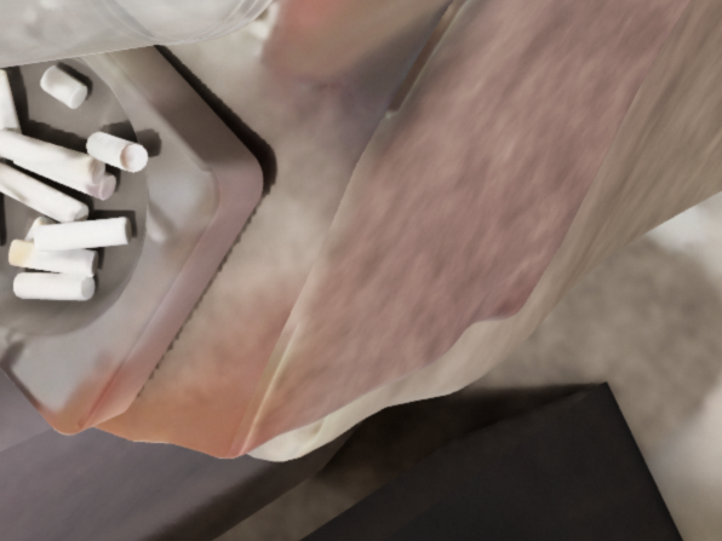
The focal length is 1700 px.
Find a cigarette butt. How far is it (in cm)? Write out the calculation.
Pixel: (21, 254)
Edge pixels: (9, 251), (98, 264)
Apparent span = sqrt((98 - 9)^2 + (264 - 251)^2) = 90 px
Actual span: about 2.5 cm
Depth = focal length * actual span / apparent span = 1700 * 2.5 / 90 = 47.2 cm
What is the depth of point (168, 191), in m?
0.439
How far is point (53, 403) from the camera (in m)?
0.470
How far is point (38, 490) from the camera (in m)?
0.818
